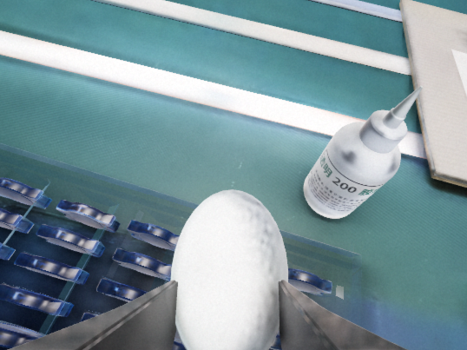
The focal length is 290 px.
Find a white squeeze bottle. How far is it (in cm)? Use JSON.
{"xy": [351, 160], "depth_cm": 20.5}
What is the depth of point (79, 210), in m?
0.211
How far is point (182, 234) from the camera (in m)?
0.112
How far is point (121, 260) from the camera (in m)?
0.201
